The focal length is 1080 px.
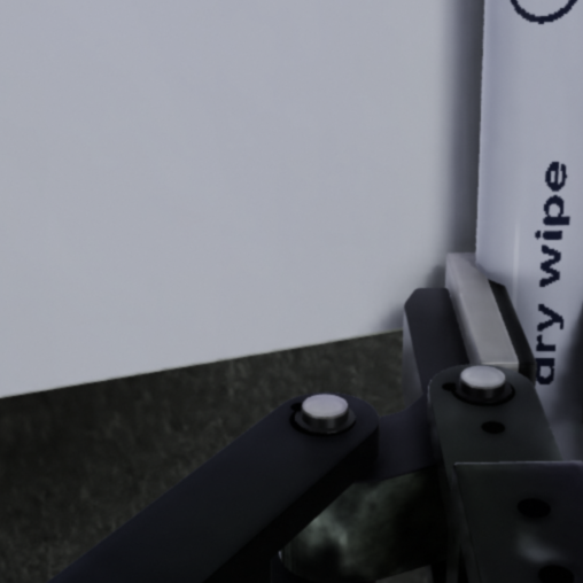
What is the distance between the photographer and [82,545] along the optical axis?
3.331 ft

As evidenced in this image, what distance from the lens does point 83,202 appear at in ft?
0.558

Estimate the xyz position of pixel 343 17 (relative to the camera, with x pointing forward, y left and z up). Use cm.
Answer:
(16.2, -0.8, 4.0)

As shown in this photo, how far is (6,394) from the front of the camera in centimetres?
17.9

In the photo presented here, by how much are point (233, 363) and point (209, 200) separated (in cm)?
80.1

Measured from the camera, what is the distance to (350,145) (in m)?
0.167

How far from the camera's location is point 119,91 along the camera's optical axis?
0.166 metres

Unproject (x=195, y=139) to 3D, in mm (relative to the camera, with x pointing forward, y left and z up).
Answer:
(167, 15, 23)

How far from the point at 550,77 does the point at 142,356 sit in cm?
7.7

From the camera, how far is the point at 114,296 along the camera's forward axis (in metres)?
0.174

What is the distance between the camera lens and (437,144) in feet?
0.545

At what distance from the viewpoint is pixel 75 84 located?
0.165 m

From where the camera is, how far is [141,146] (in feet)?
0.550

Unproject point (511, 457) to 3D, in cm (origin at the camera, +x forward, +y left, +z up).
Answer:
(11.2, -2.3, -1.7)

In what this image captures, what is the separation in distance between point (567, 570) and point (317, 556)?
39 mm
